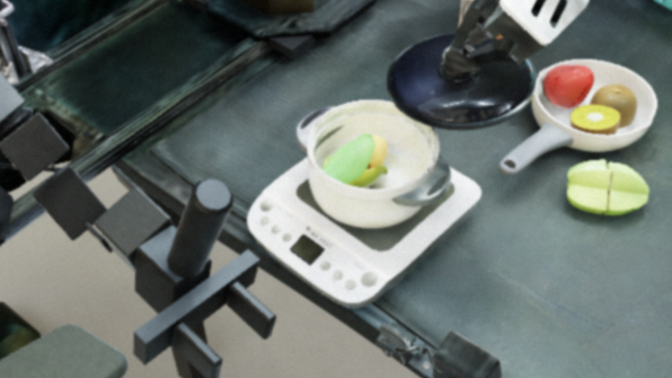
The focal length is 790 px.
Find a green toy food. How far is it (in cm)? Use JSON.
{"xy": [621, 202], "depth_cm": 72.8}
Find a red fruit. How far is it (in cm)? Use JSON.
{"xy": [557, 83], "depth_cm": 80.8}
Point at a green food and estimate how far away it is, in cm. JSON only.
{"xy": [347, 168], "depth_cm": 70.5}
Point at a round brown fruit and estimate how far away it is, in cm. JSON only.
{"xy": [604, 95], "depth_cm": 80.3}
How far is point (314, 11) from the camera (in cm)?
93.6
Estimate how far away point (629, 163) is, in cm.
78.7
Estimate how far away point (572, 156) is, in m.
0.797
